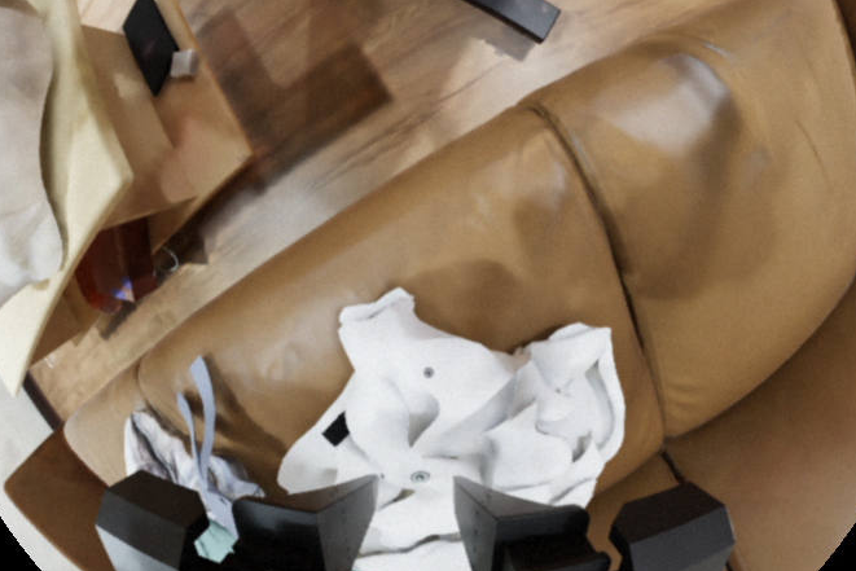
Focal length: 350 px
Prompt: Is the couch seat cushion seen at (x=684, y=206) left or right of the robot hand?
(A) right (B) left
Response: A

Prompt: In this picture, point (x=771, y=271) is left of the gripper or right?
(A) left (B) right
Response: B

Prompt: Side offset from my fingertips to point (x=203, y=368)?
(A) right: 0.228 m (B) left: 0.228 m
Response: B

Prompt: Does point (x=605, y=117) lie left or right of the jaws?
(A) left (B) right
Response: B

